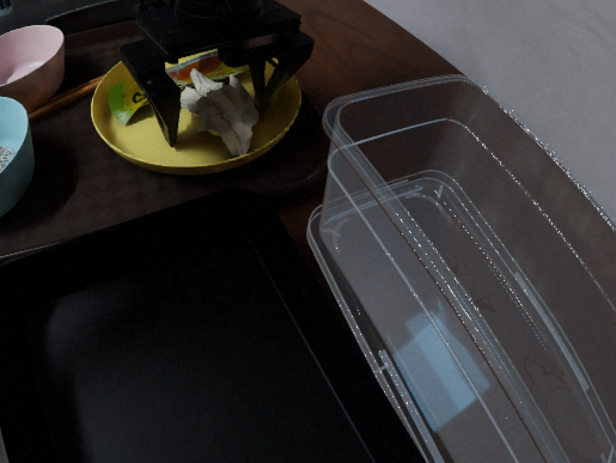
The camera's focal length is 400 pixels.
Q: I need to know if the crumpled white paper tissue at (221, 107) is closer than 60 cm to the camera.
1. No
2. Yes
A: 2
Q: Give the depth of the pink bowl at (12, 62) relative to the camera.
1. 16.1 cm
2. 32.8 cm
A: 2
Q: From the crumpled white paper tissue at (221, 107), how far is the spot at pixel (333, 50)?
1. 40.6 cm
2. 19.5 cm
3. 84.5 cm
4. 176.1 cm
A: 2
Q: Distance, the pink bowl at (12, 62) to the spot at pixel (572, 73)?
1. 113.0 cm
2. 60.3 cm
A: 2
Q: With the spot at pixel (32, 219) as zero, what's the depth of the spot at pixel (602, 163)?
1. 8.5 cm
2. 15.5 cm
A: 1
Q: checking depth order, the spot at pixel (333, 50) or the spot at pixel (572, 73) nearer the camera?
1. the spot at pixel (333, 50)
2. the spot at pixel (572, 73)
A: 2
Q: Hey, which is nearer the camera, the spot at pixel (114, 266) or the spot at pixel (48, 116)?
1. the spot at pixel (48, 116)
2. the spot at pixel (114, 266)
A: 2
